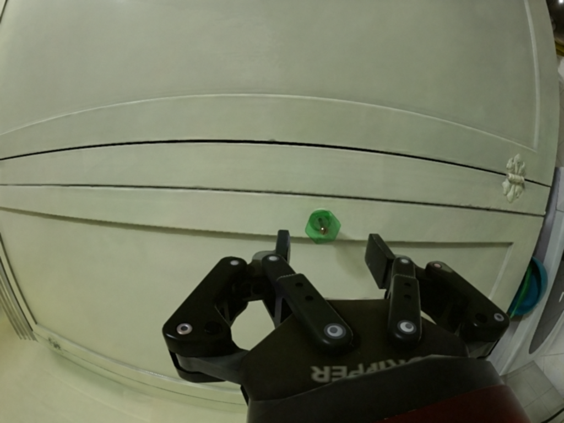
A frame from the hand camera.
### From the wrist camera's point of view, how high or low is the point at [373, 147] relative to the gripper's aim? No need to be exact.
6 cm up

### Please report the distance between the fingertips and the point at [420, 198]. No need to be exact.
13 cm

### How far forward of the tool tip is the point at [293, 213], along the tool axis? No need to be exact.
7 cm

### For alignment with the point at [373, 147], would you move the gripper left or right?
right

